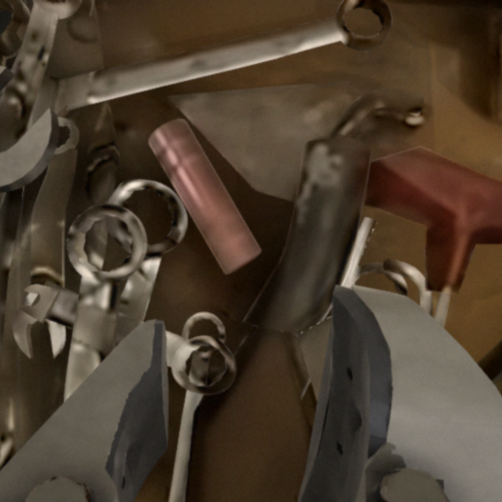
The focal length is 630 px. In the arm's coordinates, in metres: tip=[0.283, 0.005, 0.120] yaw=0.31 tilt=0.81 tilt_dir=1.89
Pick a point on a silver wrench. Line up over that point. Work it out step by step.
Silver wrench: pixel (142, 77)
Where the gripper would land: (249, 358)
Offset right in the image ≈ -0.053 m
Offset up in the image ≈ 0.121 m
Image right, in the arm's axes = (cos(yaw), sin(yaw)) = (cos(0.31), sin(0.31)) = (0.952, 0.305)
Image up, in the arm's axes = (-sin(yaw), cos(yaw)) = (-0.305, 0.952)
Move = offset right × image right + offset up × image up = -0.053 × (0.952, 0.305) + 0.121 × (-0.305, 0.952) = (-0.087, 0.099) m
New position = tip + move = (0.283, 0.005) + (-0.087, 0.099) = (0.196, 0.104) m
Length of the move = √((-0.087)² + 0.099²) = 0.132 m
Lined up before the move (within 0.02 m)? 0.132 ≥ 0.02, so no
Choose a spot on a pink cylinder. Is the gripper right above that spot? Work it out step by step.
Pink cylinder: pixel (190, 170)
Where the gripper would land: (249, 358)
Offset right in the image ≈ -0.027 m
Offset up in the image ≈ 0.075 m
Image right, in the arm's axes = (cos(yaw), sin(yaw)) = (cos(0.31), sin(0.31)) = (0.952, 0.305)
Image up, in the arm's axes = (-sin(yaw), cos(yaw)) = (-0.305, 0.952)
Move = offset right × image right + offset up × image up = -0.027 × (0.952, 0.305) + 0.075 × (-0.305, 0.952) = (-0.049, 0.063) m
New position = tip + move = (0.283, 0.005) + (-0.049, 0.063) = (0.234, 0.068) m
Length of the move = √((-0.049)² + 0.063²) = 0.080 m
Lined up (within 0.02 m)? 0.080 ≥ 0.02, so no
